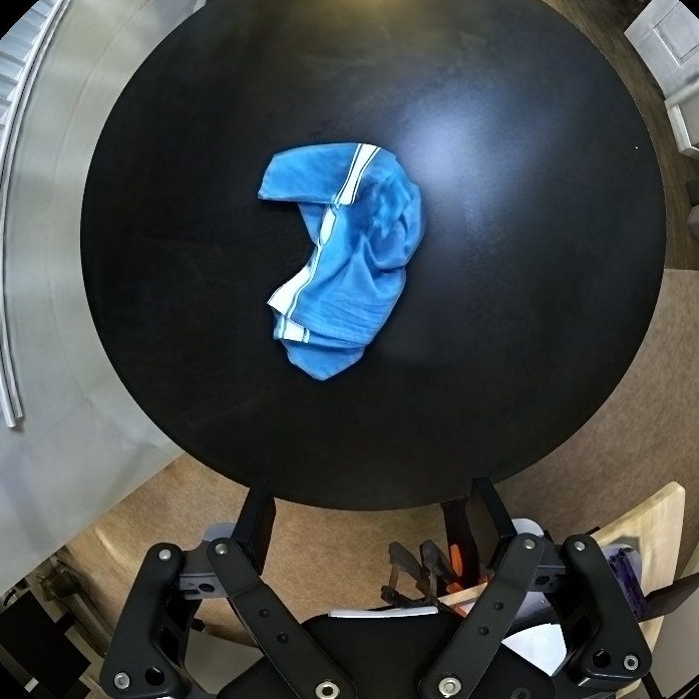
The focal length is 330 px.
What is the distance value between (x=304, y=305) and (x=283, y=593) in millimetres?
1822

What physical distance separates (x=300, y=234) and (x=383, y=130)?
0.18m

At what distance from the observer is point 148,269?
0.45 meters

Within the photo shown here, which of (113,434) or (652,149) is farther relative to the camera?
(113,434)

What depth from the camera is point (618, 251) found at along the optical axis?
34.4cm

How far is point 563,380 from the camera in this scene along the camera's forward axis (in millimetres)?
387

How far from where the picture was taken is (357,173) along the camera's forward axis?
36.3 cm

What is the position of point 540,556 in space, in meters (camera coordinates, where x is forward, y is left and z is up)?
(0.077, -0.060, -0.066)

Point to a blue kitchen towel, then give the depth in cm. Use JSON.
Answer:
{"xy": [360, 198], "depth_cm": 36.2}

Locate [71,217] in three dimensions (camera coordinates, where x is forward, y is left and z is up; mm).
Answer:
(649, 803, 380)

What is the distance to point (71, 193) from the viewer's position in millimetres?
633

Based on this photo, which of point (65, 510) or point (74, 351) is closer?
point (65, 510)

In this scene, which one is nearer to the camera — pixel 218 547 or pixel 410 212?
pixel 218 547

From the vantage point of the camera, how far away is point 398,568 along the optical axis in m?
0.46

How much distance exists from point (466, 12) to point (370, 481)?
78.4 cm

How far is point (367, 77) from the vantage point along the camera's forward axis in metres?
0.36

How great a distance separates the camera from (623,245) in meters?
0.34

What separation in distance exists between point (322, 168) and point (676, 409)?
1.82m
